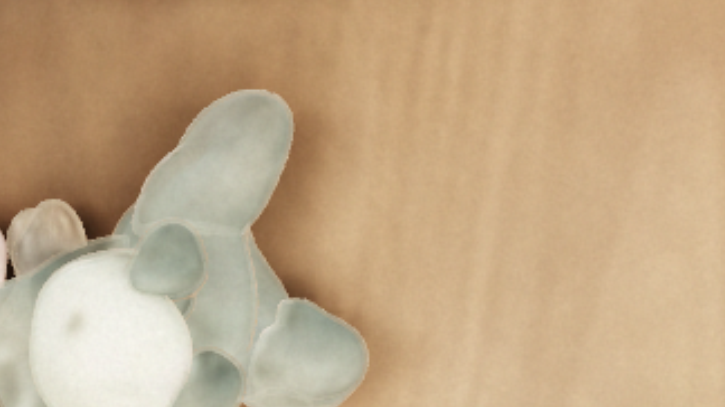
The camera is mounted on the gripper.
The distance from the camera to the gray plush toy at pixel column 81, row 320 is 17.7 cm.
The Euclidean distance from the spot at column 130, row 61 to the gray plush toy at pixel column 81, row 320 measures 5.6 cm.
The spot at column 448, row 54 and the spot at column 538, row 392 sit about 7.0 cm from each other.
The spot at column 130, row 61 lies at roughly 20.9 cm from the camera.
